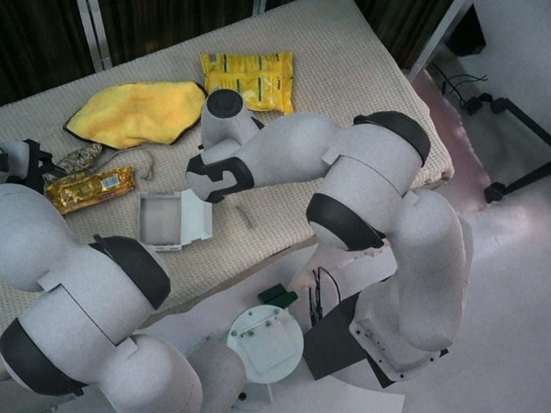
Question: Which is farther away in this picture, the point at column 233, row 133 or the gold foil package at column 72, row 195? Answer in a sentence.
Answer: The gold foil package at column 72, row 195 is more distant.

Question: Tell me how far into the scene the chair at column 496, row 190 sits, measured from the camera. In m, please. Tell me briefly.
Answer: 2.42 m, roughly.

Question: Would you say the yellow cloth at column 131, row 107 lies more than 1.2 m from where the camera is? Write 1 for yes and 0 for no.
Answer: 1

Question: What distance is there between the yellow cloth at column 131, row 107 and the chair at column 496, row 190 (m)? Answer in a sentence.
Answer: The distance is about 1.45 m.

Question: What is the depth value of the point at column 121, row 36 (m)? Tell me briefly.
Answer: 1.97 m from the camera.

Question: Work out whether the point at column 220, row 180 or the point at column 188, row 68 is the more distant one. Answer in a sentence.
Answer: The point at column 188, row 68 is the farther one.

